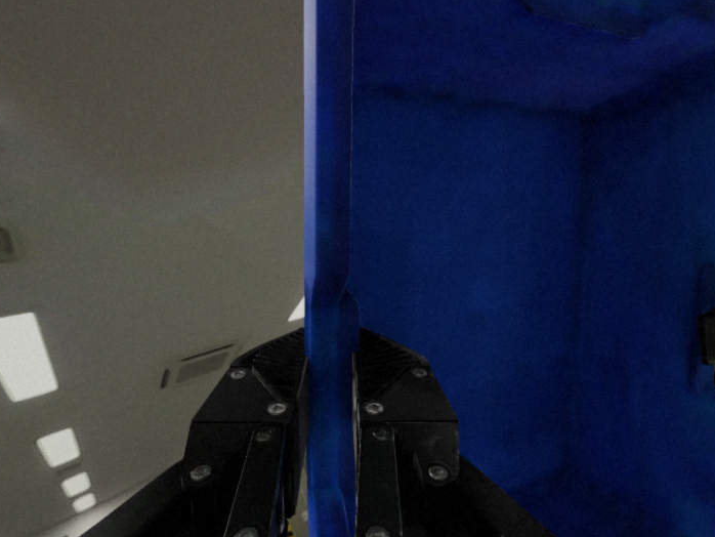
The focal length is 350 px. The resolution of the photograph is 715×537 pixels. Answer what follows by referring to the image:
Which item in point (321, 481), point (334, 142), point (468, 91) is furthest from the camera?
point (468, 91)

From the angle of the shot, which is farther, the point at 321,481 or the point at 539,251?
the point at 539,251

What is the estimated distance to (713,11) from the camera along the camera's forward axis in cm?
15.7

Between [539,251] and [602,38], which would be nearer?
[602,38]

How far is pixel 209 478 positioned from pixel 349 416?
67mm

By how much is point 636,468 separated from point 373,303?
20.6 cm

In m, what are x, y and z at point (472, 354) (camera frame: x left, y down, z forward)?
(-0.074, 0.055, 0.229)

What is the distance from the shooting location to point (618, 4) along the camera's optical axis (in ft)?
0.490

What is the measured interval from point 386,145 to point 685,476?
26.1cm

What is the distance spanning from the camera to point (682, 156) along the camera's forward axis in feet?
0.668

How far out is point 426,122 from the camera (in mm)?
197

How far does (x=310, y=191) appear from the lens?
0.341ft

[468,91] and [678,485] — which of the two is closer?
[468,91]

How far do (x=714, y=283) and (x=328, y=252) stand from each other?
0.229 meters

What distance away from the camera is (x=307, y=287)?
0.368 feet

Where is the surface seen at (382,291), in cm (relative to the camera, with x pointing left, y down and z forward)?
(-1.4, 1.3, 19.9)

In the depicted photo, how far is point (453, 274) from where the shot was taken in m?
0.216

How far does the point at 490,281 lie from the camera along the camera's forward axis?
0.747ft

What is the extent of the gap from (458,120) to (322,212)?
143 millimetres

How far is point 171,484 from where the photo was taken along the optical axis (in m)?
0.070

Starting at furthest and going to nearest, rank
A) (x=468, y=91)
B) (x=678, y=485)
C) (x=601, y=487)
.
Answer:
(x=601, y=487)
(x=678, y=485)
(x=468, y=91)

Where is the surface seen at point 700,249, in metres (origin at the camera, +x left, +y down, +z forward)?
(-0.192, -0.011, 0.202)

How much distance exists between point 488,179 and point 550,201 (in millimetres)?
54
